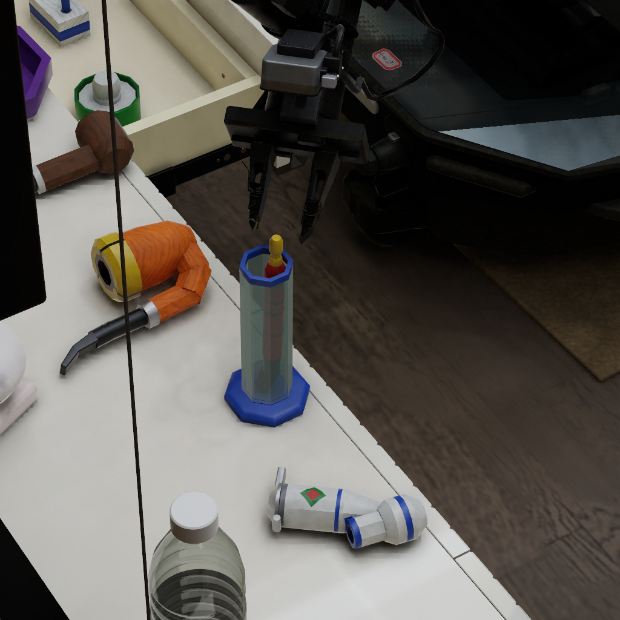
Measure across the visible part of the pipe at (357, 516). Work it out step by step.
True span ≈ 11.7 cm
Opposite edges: (268, 497), (422, 531)
Span in the image = √((422 − 268)² + (531 − 497)²) = 158 px
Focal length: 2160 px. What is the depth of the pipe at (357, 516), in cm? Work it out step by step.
Depth = focal length × true span ÷ span in the image = 2160 × 11.7 ÷ 158 = 159.9 cm
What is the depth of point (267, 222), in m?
2.500
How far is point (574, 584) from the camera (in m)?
2.131
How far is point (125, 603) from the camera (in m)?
1.574
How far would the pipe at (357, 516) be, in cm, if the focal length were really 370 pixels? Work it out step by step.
Depth = focal length × true span ÷ span in the image = 370 × 11.7 ÷ 158 = 27.4 cm
